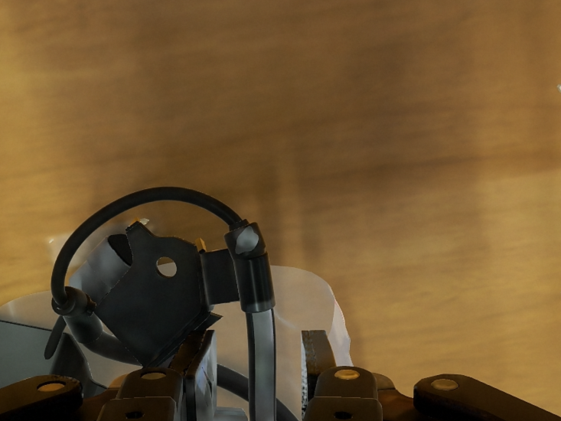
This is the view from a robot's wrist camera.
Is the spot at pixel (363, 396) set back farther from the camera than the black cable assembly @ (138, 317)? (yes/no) No
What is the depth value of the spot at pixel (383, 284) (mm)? 238 millimetres
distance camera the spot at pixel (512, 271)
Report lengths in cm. 23.7 centimetres
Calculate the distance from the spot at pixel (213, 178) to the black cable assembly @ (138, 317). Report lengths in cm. 5.7 centimetres
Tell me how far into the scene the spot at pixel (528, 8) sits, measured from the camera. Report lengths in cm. 20.8 centimetres
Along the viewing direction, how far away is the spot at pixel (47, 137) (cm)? 22.1 centimetres
